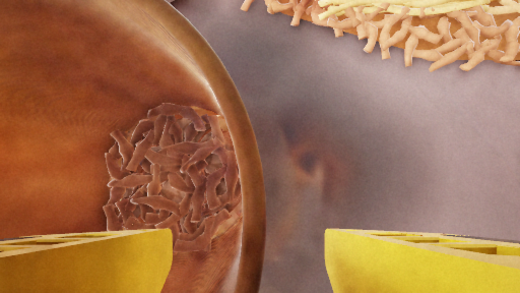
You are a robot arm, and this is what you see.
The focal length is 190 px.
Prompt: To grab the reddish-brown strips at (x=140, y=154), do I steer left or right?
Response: In this image, the reddish-brown strips at (x=140, y=154) sits on the gripper's left.

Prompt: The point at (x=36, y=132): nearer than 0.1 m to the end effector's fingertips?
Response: No

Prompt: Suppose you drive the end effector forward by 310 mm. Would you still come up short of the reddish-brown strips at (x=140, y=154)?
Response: No

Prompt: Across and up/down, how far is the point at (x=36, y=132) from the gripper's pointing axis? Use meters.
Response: To line the gripper up with the point at (x=36, y=132) in its own frame, it should move 0.212 m left and 0.044 m up.

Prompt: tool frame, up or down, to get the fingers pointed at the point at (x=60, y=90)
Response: For pointing at the point at (x=60, y=90), the required vertical shift in the gripper's frame is up.

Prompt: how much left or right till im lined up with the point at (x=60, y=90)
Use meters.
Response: For the fingers to line up with the point at (x=60, y=90), the hand should shift 0.181 m left.

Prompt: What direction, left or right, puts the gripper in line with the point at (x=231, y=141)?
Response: To center on the point at (x=231, y=141), the arm must translate left.

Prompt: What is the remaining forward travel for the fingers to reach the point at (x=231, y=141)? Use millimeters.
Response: The remaining forward travel before the fingers are even with the point at (x=231, y=141) is 195 mm.

